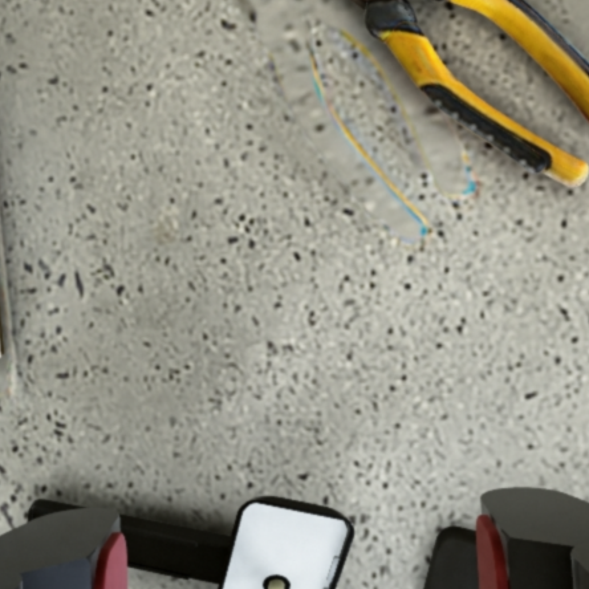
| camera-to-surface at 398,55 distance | 260mm. |
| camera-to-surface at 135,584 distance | 291mm. |
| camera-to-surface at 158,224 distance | 281mm. |
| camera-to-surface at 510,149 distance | 258mm. |
